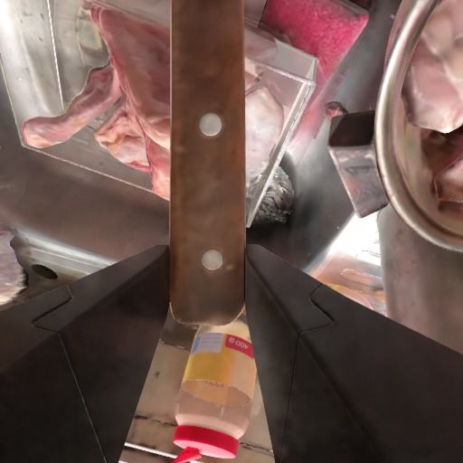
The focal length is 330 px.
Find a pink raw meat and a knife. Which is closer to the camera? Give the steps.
Pink raw meat: pixel (99, 93), depth ≈ 34.4 cm
Knife: pixel (199, 72), depth ≈ 8.3 cm
Depths: 8.3 < 34.4
Answer: knife
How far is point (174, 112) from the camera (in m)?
0.085
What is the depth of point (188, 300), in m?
0.090
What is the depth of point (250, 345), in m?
0.380
